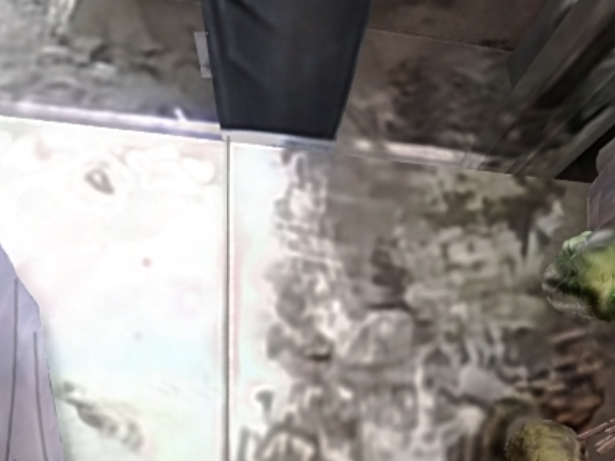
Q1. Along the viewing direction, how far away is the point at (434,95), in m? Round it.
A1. 0.83

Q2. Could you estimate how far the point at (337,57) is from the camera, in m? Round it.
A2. 0.59

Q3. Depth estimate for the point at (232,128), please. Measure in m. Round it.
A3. 0.60

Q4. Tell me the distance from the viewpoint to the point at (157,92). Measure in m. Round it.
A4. 0.68

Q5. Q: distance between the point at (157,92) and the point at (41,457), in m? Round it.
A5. 0.55

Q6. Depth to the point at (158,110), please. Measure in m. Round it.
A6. 0.67

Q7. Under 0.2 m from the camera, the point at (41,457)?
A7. Nope.

